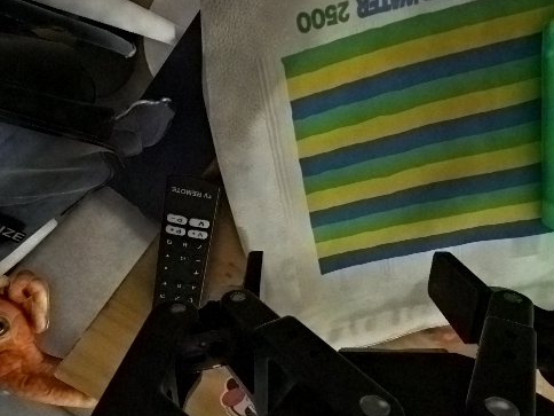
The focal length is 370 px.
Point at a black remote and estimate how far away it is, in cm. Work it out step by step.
Pixel: (198, 220)
Edge pixels: (159, 240), (211, 246)
Size in the image = √((211 - 159)² + (246 - 240)²) = 52 px
Real size ≈ 3.7 cm
Depth = focal length · real size / size in the image = 370 · 3.7 / 52 = 26.3 cm
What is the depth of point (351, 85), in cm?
23.4
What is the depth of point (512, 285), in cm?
28.0
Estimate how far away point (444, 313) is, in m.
0.150
